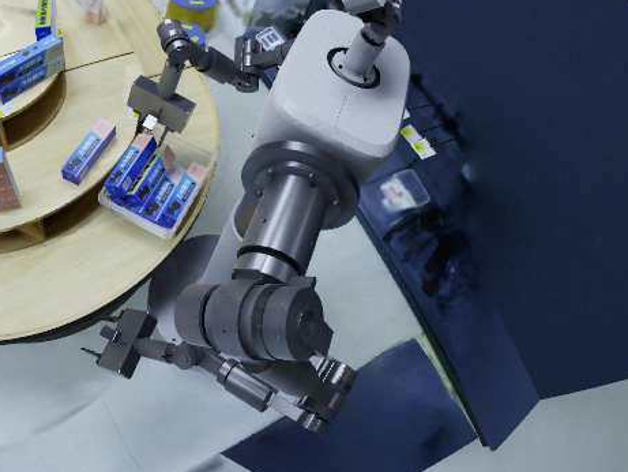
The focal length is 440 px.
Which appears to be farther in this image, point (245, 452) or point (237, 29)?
point (237, 29)

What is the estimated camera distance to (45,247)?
1117mm

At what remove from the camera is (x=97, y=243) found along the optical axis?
46.69 inches

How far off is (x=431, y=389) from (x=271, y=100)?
183.4cm

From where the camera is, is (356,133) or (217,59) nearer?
(356,133)

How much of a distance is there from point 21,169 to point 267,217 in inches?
35.82

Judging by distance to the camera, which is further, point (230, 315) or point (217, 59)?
point (217, 59)

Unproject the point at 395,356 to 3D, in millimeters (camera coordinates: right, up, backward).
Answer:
(401, -563, -2036)

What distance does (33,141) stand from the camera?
108.8 cm

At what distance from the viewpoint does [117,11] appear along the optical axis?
1638 mm

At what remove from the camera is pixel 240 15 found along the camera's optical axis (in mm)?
2461

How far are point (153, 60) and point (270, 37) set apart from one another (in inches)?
40.42

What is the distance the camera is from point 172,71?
36.43 inches

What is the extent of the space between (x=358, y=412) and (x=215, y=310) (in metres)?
1.551

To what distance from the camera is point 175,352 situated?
88.6 centimetres

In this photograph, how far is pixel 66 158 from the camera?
110.5cm

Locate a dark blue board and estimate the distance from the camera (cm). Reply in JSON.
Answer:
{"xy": [424, 424], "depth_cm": 194.0}

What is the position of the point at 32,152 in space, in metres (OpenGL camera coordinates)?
(-0.797, 0.259, -1.072)
